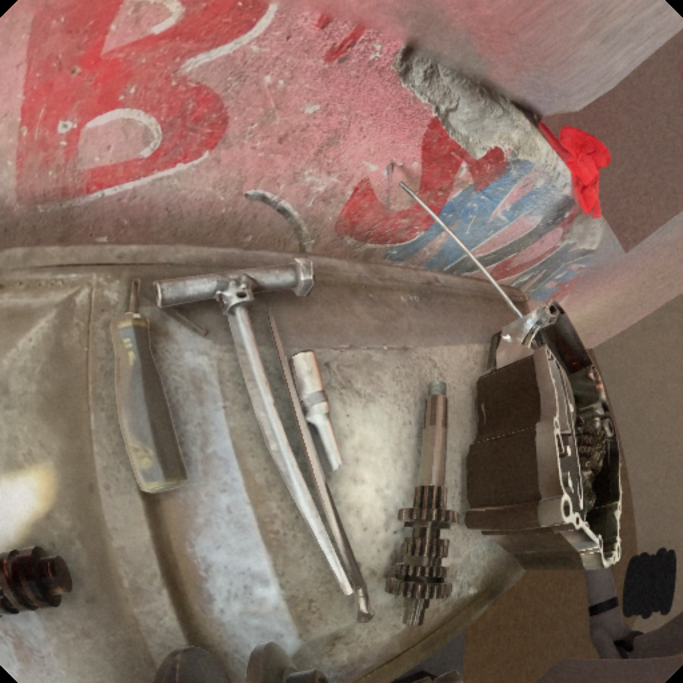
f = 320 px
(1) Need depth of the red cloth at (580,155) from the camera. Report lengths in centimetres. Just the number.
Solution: 41
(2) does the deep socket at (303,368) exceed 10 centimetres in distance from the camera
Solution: yes
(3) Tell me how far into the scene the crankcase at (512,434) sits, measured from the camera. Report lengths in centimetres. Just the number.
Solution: 25
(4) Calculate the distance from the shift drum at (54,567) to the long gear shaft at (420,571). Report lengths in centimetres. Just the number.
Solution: 23
